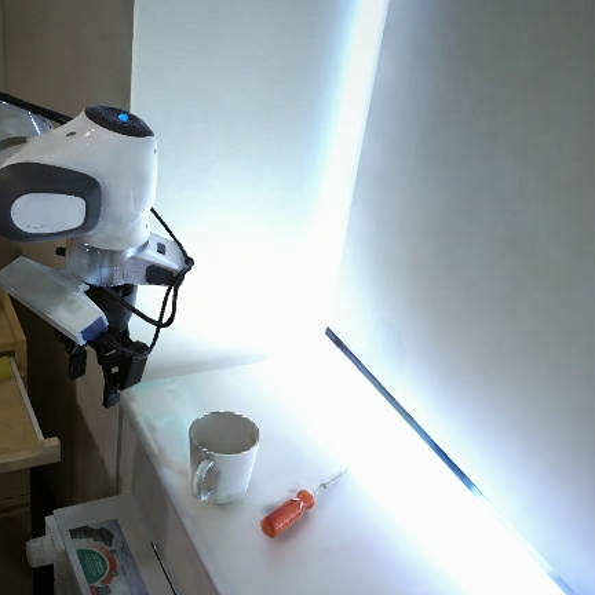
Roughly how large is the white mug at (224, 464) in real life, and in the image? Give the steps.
Real size ≈ 12.7 cm
Endpoints: (224, 412), (224, 505)
Size in the image = 505 - 412 = 93 px
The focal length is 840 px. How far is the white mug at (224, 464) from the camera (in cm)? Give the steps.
Distance = focal length · real size / size in the image = 840 · 12.7 / 93 = 114.7 cm
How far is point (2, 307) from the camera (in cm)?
158.2
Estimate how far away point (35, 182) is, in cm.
78.5
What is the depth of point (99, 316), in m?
0.842
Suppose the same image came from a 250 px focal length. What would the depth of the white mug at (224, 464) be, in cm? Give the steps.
Distance = focal length · real size / size in the image = 250 · 12.7 / 93 = 34.1 cm
